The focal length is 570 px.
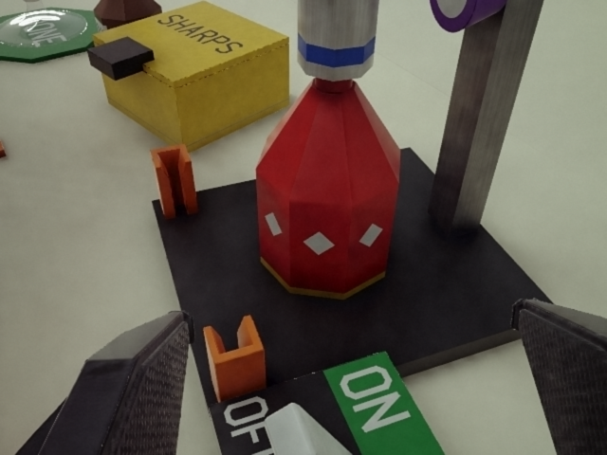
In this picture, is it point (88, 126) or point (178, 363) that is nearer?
point (178, 363)

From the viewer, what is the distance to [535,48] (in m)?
0.443

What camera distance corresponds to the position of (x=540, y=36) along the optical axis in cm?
46.1

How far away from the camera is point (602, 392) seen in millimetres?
74

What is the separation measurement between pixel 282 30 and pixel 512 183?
24.5 centimetres

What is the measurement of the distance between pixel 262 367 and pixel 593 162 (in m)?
0.245

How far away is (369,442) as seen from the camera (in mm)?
175

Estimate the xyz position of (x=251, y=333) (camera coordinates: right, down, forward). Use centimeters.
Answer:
(-1.7, 3.4, 18.1)

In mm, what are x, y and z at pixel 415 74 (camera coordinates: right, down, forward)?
(81, -110, 408)

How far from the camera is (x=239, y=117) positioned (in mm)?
343

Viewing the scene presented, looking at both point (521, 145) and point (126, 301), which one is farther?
point (521, 145)

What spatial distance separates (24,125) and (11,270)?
0.430 feet

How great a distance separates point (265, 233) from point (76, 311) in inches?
3.43

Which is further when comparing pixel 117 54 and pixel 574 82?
pixel 574 82

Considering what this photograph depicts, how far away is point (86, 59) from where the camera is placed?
0.421m

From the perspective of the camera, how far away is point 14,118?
0.357m

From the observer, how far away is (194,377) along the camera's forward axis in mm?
216
